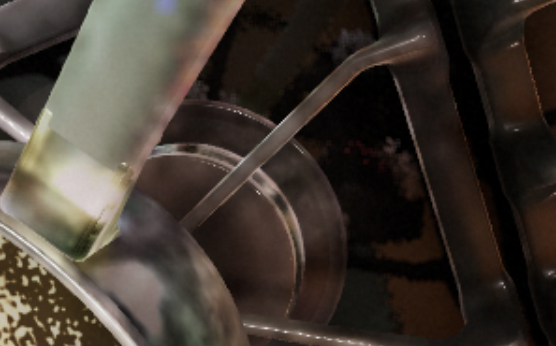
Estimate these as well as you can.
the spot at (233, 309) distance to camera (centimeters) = 19.0
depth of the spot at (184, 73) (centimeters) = 11.1
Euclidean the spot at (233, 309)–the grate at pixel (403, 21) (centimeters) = 10.7
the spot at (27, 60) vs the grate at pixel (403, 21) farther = spot at (27, 60)
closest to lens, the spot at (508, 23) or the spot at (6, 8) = spot at (508, 23)
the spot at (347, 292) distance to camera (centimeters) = 27.4
